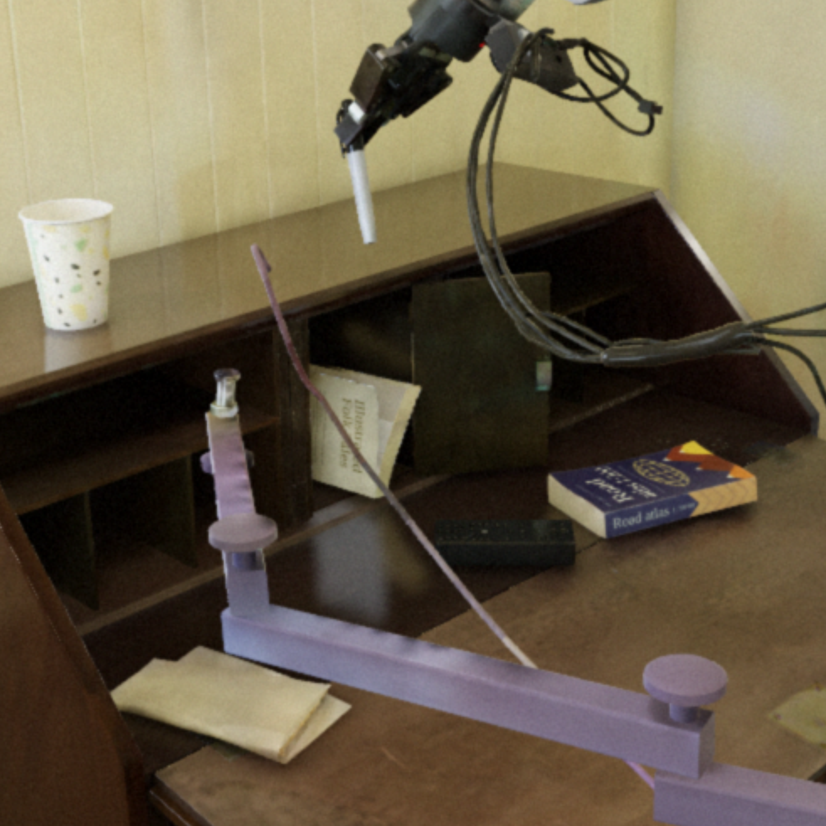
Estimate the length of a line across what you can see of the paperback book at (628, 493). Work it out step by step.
Real span ≈ 20.3 cm
Edge pixels: (560, 509), (743, 468)
Span in the image = √((743 - 560)² + (509 - 468)²) = 188 px
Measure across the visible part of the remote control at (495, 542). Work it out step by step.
Real span ≈ 13.7 cm
Edge pixels: (434, 542), (575, 542)
Span in the image = 575 - 434 = 141 px
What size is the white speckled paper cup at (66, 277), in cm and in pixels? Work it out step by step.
Real span ≈ 13.2 cm
Edge pixels: (66, 198), (66, 329)
Span in the image = 329 - 198 = 131 px
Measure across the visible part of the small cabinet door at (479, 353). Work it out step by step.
Real span ≈ 22.4 cm
Edge pixels: (479, 277), (481, 470)
Span in the image = √((481 - 479)² + (470 - 277)²) = 193 px
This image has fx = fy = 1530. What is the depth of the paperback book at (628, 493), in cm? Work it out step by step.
Distance = focal length × real span / span in the image = 1530 × 20.3 / 188 = 165.2 cm
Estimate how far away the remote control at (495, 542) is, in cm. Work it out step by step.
Distance = focal length × real span / span in the image = 1530 × 13.7 / 141 = 148.7 cm
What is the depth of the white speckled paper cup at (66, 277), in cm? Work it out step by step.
Distance = focal length × real span / span in the image = 1530 × 13.2 / 131 = 154.2 cm
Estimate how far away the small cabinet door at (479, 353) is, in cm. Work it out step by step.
Distance = focal length × real span / span in the image = 1530 × 22.4 / 193 = 177.6 cm
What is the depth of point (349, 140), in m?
1.395
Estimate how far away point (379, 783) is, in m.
1.200
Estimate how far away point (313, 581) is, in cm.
149.0
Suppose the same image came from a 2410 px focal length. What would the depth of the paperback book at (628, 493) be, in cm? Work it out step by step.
Distance = focal length × real span / span in the image = 2410 × 20.3 / 188 = 260.2 cm
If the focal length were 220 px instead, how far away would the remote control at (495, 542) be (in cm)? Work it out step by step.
Distance = focal length × real span / span in the image = 220 × 13.7 / 141 = 21.4 cm
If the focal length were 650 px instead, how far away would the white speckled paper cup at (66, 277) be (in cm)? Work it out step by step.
Distance = focal length × real span / span in the image = 650 × 13.2 / 131 = 65.5 cm
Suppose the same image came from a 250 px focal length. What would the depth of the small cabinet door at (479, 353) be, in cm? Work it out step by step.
Distance = focal length × real span / span in the image = 250 × 22.4 / 193 = 29.0 cm
